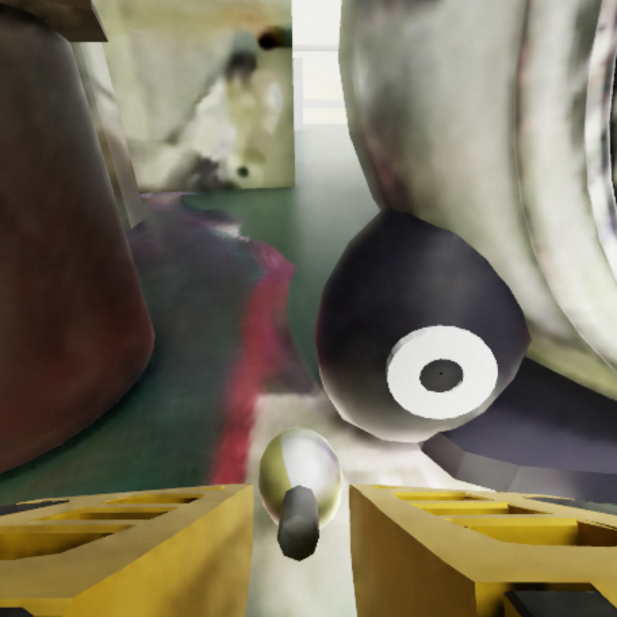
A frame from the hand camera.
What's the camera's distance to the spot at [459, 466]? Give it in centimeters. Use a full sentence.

The spot at [459, 466] sits 9.6 centimeters from the camera.

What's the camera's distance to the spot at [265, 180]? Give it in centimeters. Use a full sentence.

The spot at [265, 180] sits 33.8 centimeters from the camera.

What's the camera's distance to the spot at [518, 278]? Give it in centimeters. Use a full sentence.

The spot at [518, 278] sits 7.3 centimeters from the camera.

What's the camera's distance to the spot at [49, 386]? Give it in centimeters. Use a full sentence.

The spot at [49, 386] sits 9.2 centimeters from the camera.

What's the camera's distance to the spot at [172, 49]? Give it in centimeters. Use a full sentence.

The spot at [172, 49] sits 26.1 centimeters from the camera.

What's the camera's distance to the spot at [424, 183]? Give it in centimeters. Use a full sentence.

The spot at [424, 183] sits 7.2 centimeters from the camera.

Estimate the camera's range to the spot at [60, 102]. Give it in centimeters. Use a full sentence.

The estimated depth of the spot at [60, 102] from the camera is 7.5 centimeters.

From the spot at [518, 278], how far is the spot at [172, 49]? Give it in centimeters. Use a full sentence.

The actual distance between the spot at [518, 278] and the spot at [172, 49] is close to 33.0 centimeters.

